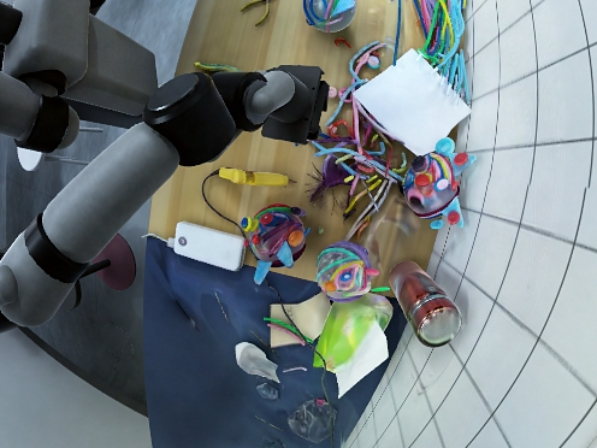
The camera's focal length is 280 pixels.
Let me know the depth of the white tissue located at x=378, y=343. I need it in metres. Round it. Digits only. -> 0.46
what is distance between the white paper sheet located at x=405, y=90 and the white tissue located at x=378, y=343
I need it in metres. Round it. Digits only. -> 0.46
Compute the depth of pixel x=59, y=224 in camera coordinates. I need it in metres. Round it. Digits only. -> 0.15
